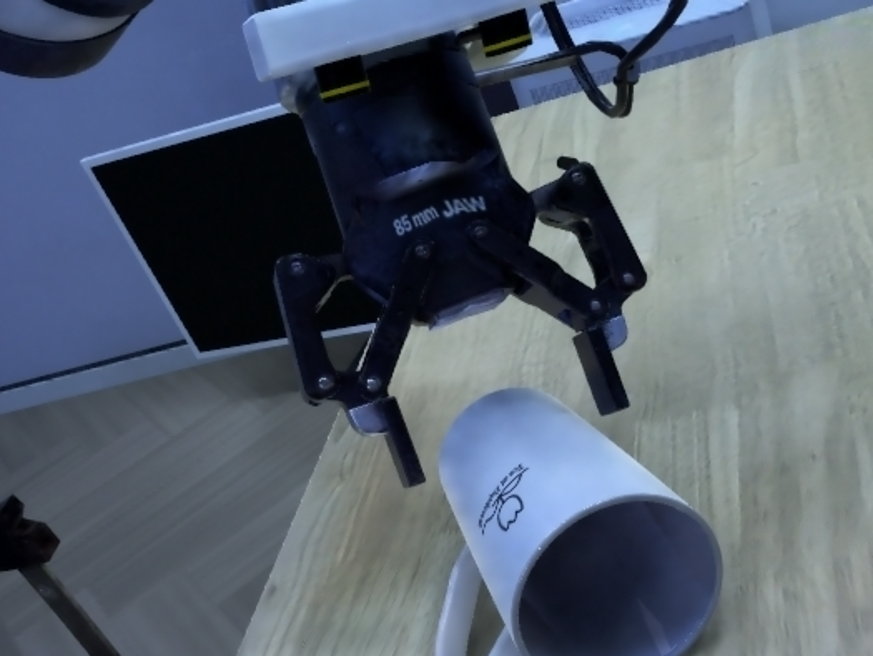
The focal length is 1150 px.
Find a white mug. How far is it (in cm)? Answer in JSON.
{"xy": [619, 575], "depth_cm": 48.7}
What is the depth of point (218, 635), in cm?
171.5
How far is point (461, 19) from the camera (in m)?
0.394
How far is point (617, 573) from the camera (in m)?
0.488
